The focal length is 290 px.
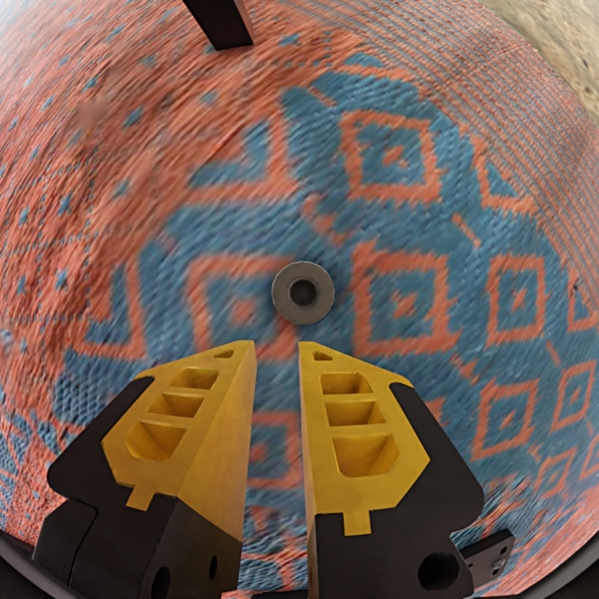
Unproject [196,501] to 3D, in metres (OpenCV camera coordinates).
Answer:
(-0.017, 0.034, 0.039)

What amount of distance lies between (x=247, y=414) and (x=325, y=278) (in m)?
0.055

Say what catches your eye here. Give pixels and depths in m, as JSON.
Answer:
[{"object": "small grey hollow cylinder", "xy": [305, 302], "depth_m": 0.116}]

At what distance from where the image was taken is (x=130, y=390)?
5.8 centimetres

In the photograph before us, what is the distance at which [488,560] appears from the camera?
0.399 ft

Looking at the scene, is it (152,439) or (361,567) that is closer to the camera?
(361,567)

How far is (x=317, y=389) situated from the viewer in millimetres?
62

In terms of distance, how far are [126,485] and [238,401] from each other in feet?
0.131

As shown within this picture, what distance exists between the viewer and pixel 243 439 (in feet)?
0.251

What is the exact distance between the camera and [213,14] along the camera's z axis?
0.085 meters

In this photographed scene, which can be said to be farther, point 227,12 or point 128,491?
point 227,12

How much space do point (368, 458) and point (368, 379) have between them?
1.9 cm

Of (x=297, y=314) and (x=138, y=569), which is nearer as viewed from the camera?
(x=138, y=569)

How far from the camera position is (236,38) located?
105mm

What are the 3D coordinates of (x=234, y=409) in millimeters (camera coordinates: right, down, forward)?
(-16, 27, 67)

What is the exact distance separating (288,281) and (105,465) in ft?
0.276

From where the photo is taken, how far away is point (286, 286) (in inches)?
4.23

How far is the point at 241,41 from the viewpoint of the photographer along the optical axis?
0.109 meters
